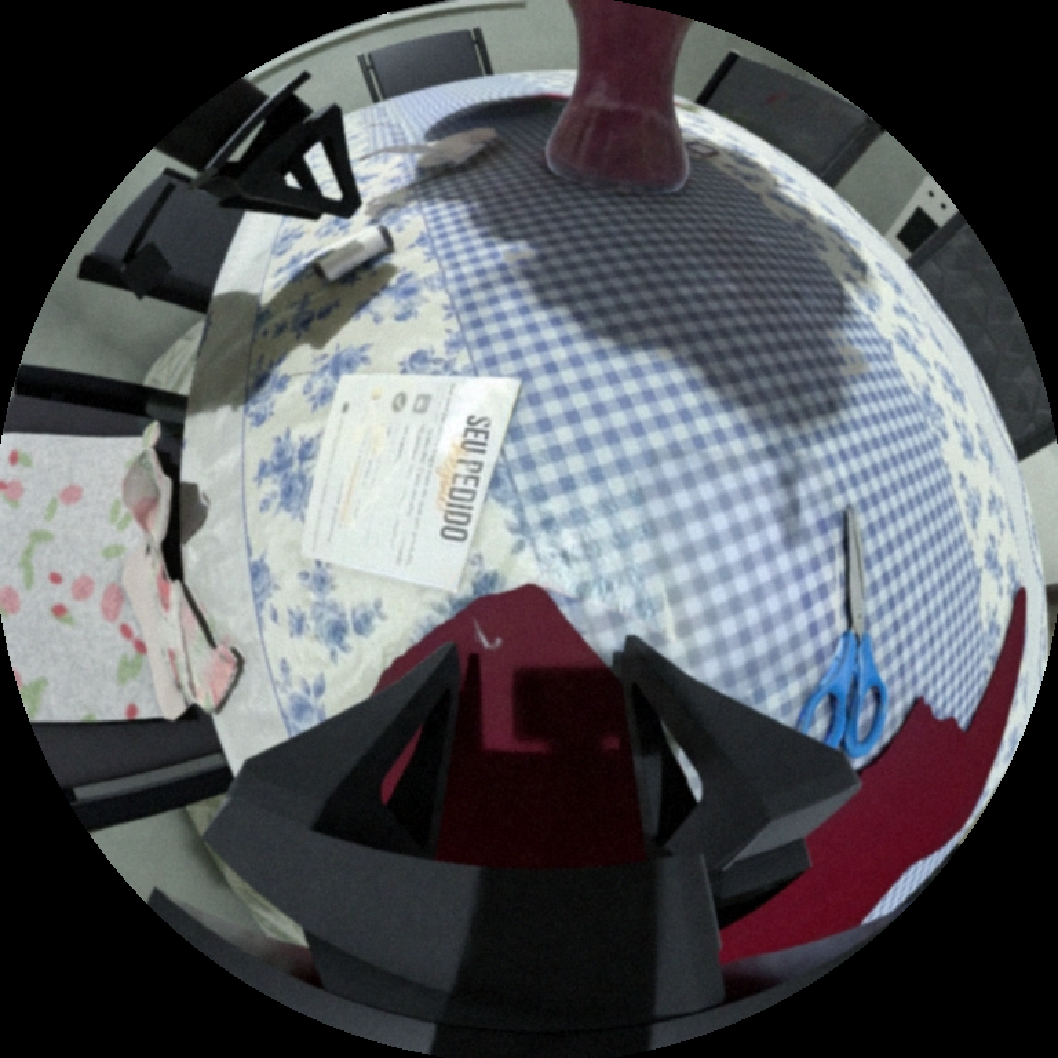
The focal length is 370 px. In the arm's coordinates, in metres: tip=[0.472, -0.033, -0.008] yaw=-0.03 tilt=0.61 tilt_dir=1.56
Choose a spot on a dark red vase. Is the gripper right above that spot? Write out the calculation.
Dark red vase: at (599, 120)
Where the gripper would land: (541, 646)
Gap right in the image ≈ 0.056 m
Gap up in the image ≈ 0.356 m
Image right, in the arm's axes = (cos(yaw), sin(yaw)) = (cos(-0.03), sin(-0.03)) = (1.000, -0.030)
Image up, in the arm's axes = (-sin(yaw), cos(yaw)) = (0.030, 1.000)
Move = gap right × image right + gap up × image up = 0.056 × (1.000, -0.030) + 0.356 × (0.030, 1.000) = (0.067, 0.354) m
Target = tip + move = (0.472, -0.033) + (0.067, 0.354) = (0.539, 0.321) m
Distance to move = √(0.067² + 0.354²) = 0.360 m
Lined up (within 0.02 m)? 0.360 ≥ 0.02, so no
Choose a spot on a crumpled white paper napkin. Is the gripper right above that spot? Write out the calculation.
Crumpled white paper napkin: at (466, 148)
Where the gripper would land: (541, 646)
Gap right in the image ≈ -0.058 m
Gap up in the image ≈ 0.408 m
Image right, in the arm's axes = (cos(yaw), sin(yaw)) = (cos(-0.03), sin(-0.03)) = (1.000, -0.030)
Image up, in the arm's axes = (-sin(yaw), cos(yaw)) = (0.030, 1.000)
Move = gap right × image right + gap up × image up = -0.058 × (1.000, -0.030) + 0.408 × (0.030, 1.000) = (-0.046, 0.410) m
Target = tip + move = (0.472, -0.033) + (-0.046, 0.410) = (0.426, 0.377) m
Distance to move = √((-0.046)² + 0.410²) = 0.413 m
Lined up (within 0.02 m)? 0.413 ≥ 0.02, so no
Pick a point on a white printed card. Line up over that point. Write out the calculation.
White printed card: at (380, 453)
Where the gripper would land: (541, 646)
Gap right in the image ≈ -0.076 m
Gap up in the image ≈ 0.087 m
Image right, in the arm's axes = (cos(yaw), sin(yaw)) = (cos(-0.03), sin(-0.03)) = (1.000, -0.030)
Image up, in the arm's axes = (-sin(yaw), cos(yaw)) = (0.030, 1.000)
Move = gap right × image right + gap up × image up = -0.076 × (1.000, -0.030) + 0.087 × (0.030, 1.000) = (-0.073, 0.089) m
Target = tip + move = (0.472, -0.033) + (-0.073, 0.089) = (0.399, 0.056) m
Distance to move = √((-0.073)² + 0.089²) = 0.115 m
Lined up already (within 0.02 m)? 0.115 ≥ 0.02, so no
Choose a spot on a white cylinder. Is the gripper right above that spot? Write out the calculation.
White cylinder: at (324, 272)
Where the gripper would land: (541, 646)
Gap right in the image ≈ -0.145 m
Gap up in the image ≈ 0.231 m
Image right, in the arm's axes = (cos(yaw), sin(yaw)) = (cos(-0.03), sin(-0.03)) = (1.000, -0.030)
Image up, in the arm's axes = (-sin(yaw), cos(yaw)) = (0.030, 1.000)
Move = gap right × image right + gap up × image up = -0.145 × (1.000, -0.030) + 0.231 × (0.030, 1.000) = (-0.138, 0.235) m
Target = tip + move = (0.472, -0.033) + (-0.138, 0.235) = (0.334, 0.202) m
Distance to move = √((-0.138)² + 0.235²) = 0.273 m
Lined up (within 0.02 m)? 0.273 ≥ 0.02, so no
